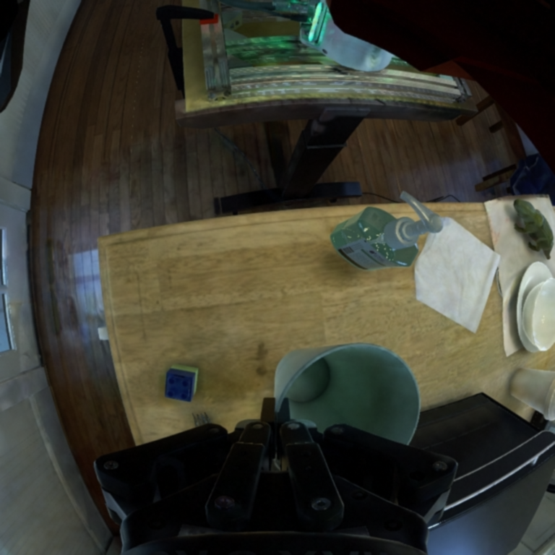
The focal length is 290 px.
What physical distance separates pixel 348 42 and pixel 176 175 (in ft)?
3.52

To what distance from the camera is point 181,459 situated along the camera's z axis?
0.297 ft

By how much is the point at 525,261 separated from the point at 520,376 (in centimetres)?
21.8

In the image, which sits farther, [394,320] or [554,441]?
[394,320]

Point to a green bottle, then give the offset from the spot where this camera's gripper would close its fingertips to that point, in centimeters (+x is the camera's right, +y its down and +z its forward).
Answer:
(359,239), offset (8.3, -11.8, 12.2)

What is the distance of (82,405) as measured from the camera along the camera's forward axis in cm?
114.4

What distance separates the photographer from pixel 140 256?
0.34 meters

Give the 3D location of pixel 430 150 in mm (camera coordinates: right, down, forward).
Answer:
(868, -720, 1371)

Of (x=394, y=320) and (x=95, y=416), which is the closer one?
(x=394, y=320)

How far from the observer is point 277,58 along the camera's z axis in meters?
0.40

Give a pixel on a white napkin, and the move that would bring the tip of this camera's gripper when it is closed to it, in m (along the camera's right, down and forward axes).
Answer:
(448, 269), offset (0.258, -0.092, 0.223)

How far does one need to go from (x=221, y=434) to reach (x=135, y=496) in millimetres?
47

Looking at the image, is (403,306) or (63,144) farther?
(63,144)

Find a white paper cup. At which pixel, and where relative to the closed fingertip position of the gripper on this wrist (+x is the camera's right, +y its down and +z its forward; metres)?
(525,386), offset (0.447, 0.118, 0.199)

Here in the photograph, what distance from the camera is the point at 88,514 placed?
1017mm

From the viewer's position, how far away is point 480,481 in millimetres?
168

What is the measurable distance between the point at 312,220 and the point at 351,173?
3.582 feet

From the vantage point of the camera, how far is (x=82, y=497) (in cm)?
104.6

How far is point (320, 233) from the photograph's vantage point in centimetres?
36.2

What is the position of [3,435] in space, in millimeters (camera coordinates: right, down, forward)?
(-1178, 678, 697)
